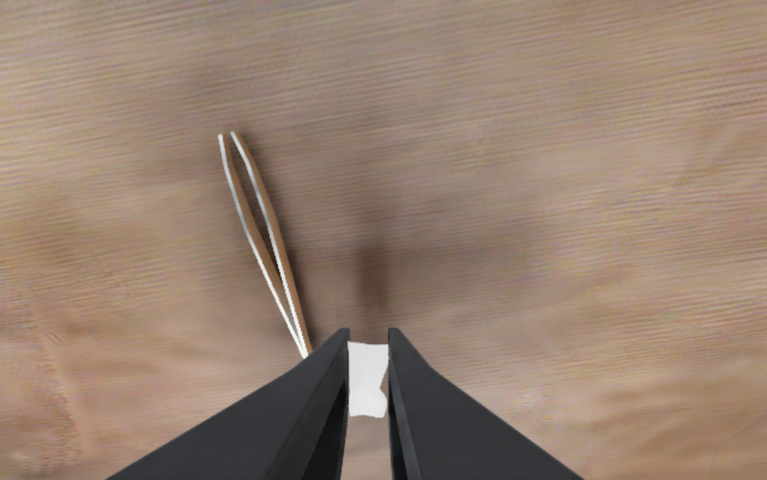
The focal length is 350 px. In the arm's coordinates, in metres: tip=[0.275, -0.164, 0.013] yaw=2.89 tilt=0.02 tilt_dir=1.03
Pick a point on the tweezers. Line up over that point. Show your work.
Tweezers: at (299, 328)
Spot straight below the gripper: (371, 318)
Error right in the picture ≈ -0.022 m
Error up in the picture ≈ 0.001 m
Picture right, in the arm's axes = (cos(yaw), sin(yaw)) = (cos(2.89), sin(2.89)) = (-0.969, 0.249)
Picture up, in the arm's axes = (-sin(yaw), cos(yaw)) = (-0.249, -0.969)
Move = error right * picture right + error up * picture up = -0.022 * (-0.969, 0.249) + 0.001 * (-0.249, -0.969) = (0.021, -0.006) m
New position = tip + move = (0.275, -0.164) + (0.021, -0.006) = (0.296, -0.170) m
Distance to move = sqrt(0.021^2 + (-0.006)^2) = 0.022 m
Lined up before the move (within 0.02 m)? 0.022 >= 0.02, so no
